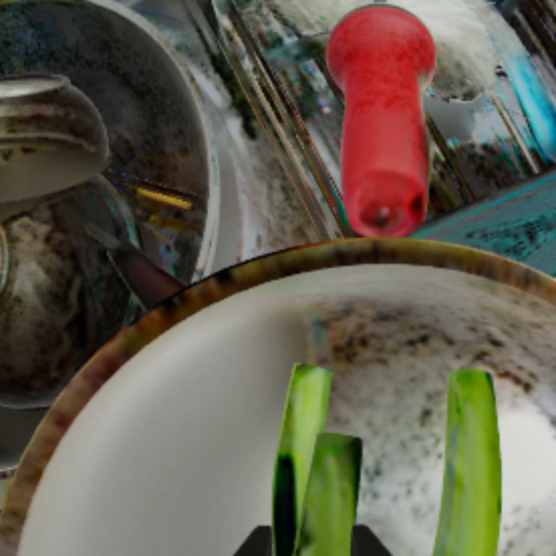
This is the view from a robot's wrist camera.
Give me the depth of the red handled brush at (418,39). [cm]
20.9 centimeters.
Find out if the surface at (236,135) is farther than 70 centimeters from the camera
No.
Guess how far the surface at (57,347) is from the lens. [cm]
27.8 centimeters.
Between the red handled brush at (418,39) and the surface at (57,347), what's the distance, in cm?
24.0 centimeters.
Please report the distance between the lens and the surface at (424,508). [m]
0.146 meters.
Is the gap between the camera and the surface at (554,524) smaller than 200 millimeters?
Yes.
